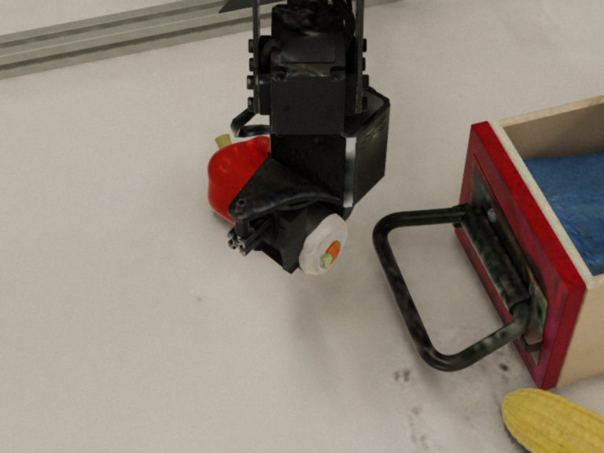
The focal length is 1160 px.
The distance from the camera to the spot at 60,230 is 67.7 cm.
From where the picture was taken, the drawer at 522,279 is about 58.9 cm away.
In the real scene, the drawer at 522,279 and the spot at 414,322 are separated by 6.0 cm, point to point.
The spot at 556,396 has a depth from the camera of 57.2 cm.
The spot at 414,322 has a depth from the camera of 58.1 cm.
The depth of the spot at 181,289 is 65.0 cm.
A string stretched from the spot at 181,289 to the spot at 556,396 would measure 21.3 cm.
